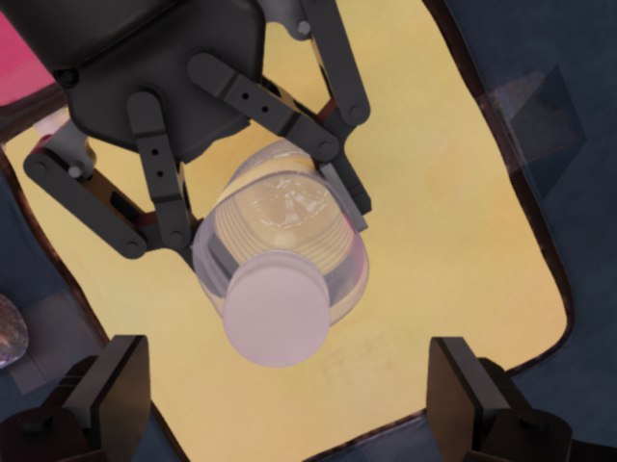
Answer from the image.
[request] how far away is the surface at (125, 374) from the surface at (363, 440)
Answer in inches.
[reply] 14.1in
[request] From the camera, how far is the surface at (281, 388), in inches?
[reply] 17.7in
[request] Which is nearest the camera out of the surface at (380, 283) and the surface at (125, 374)?
[reply] the surface at (125, 374)
